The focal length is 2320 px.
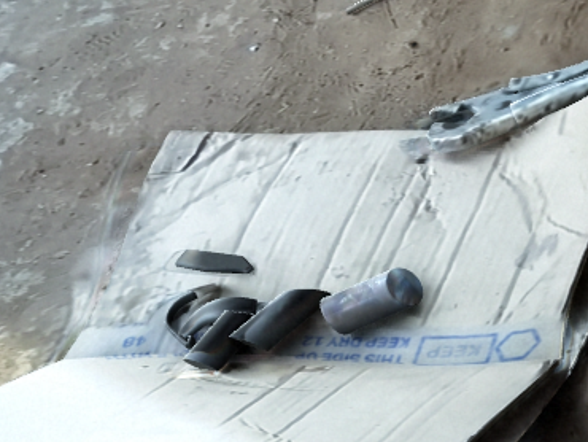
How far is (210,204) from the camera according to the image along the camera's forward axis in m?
1.683

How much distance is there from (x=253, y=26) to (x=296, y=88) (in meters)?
0.112

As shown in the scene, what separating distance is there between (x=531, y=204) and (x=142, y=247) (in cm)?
30.3

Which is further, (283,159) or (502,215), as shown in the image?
(283,159)

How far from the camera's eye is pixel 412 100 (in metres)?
1.696

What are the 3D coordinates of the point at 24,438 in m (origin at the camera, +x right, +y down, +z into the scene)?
(-0.172, 0.138, 1.483)

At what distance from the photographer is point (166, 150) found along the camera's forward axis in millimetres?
1746

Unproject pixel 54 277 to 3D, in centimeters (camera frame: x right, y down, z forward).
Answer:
(-17.7, 4.2, 171.9)

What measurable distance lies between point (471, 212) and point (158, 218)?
253mm

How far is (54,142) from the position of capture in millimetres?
1866

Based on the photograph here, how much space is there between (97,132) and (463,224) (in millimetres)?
402

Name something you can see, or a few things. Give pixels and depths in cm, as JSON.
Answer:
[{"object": "curved dark grey bracket", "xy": [215, 309], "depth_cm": 157.5}]

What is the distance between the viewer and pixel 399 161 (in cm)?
163.8

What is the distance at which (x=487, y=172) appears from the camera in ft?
5.229

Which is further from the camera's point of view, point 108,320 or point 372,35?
point 372,35

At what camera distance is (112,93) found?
6.172 ft

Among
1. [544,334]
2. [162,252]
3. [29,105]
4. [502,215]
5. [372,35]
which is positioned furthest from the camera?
[29,105]

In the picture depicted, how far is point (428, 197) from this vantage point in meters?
1.598
